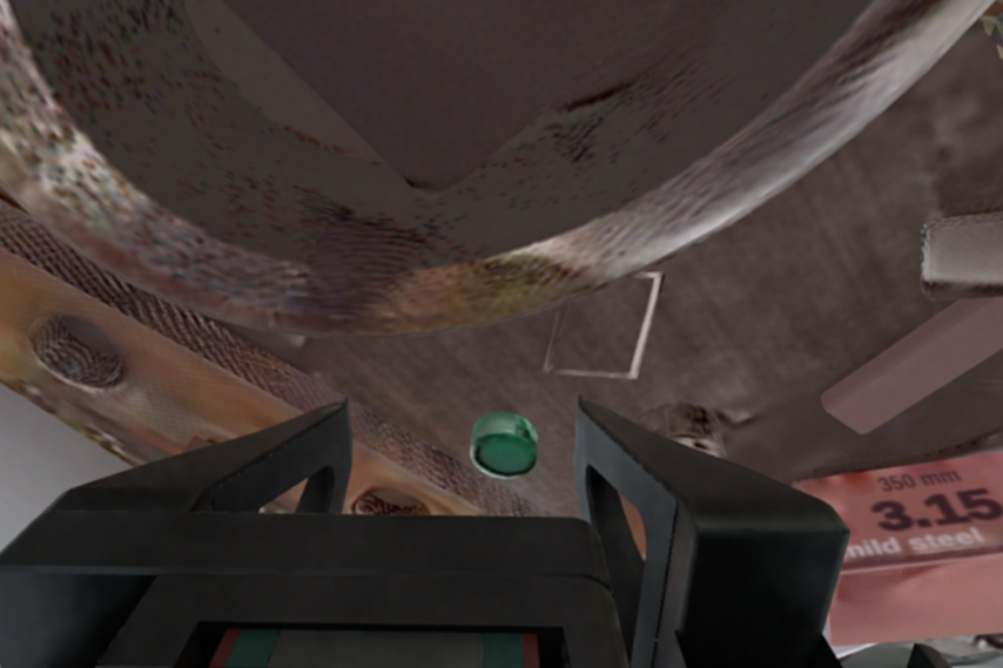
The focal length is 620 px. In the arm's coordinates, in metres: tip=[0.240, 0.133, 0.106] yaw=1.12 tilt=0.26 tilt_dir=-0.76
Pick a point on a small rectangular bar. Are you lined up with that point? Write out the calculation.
Small rectangular bar: at (963, 255)
Going straight down, the gripper lands at: (485, 260)
Offset right in the picture ≈ 0.147 m
Offset up in the picture ≈ 0.016 m
Picture right, in the arm's axes = (cos(yaw), sin(yaw)) = (cos(1.12), sin(1.12)) = (0.436, 0.900)
Picture up, in the arm's axes = (-sin(yaw), cos(yaw)) = (-0.900, 0.436)
Move = offset right × picture right + offset up × picture up = 0.147 × (0.436, 0.900) + 0.016 × (-0.900, 0.436) = (0.050, 0.139) m
Target = tip + move = (0.240, 0.133) + (0.050, 0.139) = (0.290, 0.272) m
Distance to move = √(0.050² + 0.139²) = 0.148 m
Lined up (within 0.02 m)? 0.148 ≥ 0.02, so no
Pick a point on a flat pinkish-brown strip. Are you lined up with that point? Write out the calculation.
Flat pinkish-brown strip: at (973, 336)
Going straight down, the gripper lands at: (485, 260)
Offset right in the picture ≈ 0.163 m
Offset up in the picture ≈ -0.016 m
Picture right, in the arm's axes = (cos(yaw), sin(yaw)) = (cos(1.12), sin(1.12)) = (0.436, 0.900)
Picture up, in the arm's axes = (-sin(yaw), cos(yaw)) = (-0.900, 0.436)
Move = offset right × picture right + offset up × picture up = 0.163 × (0.436, 0.900) + (-0.016) × (-0.900, 0.436) = (0.085, 0.140) m
Target = tip + move = (0.240, 0.133) + (0.085, 0.140) = (0.325, 0.273) m
Distance to move = √(0.085² + 0.140²) = 0.164 m
Lined up (within 0.02 m)? 0.164 ≥ 0.02, so no
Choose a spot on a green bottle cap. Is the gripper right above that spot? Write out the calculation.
Green bottle cap: at (495, 439)
Going straight down, the gripper lands at: (485, 260)
Offset right in the picture ≈ 0.005 m
Offset up in the picture ≈ -0.077 m
Picture right, in the arm's axes = (cos(yaw), sin(yaw)) = (cos(1.12), sin(1.12)) = (0.436, 0.900)
Picture up, in the arm's axes = (-sin(yaw), cos(yaw)) = (-0.900, 0.436)
Move = offset right × picture right + offset up × picture up = 0.005 × (0.436, 0.900) + (-0.077) × (-0.900, 0.436) = (0.071, -0.029) m
Target = tip + move = (0.240, 0.133) + (0.071, -0.029) = (0.311, 0.104) m
Distance to move = √(0.071² + (-0.029)²) = 0.077 m
Lined up (within 0.02 m)? 0.077 ≥ 0.02, so no
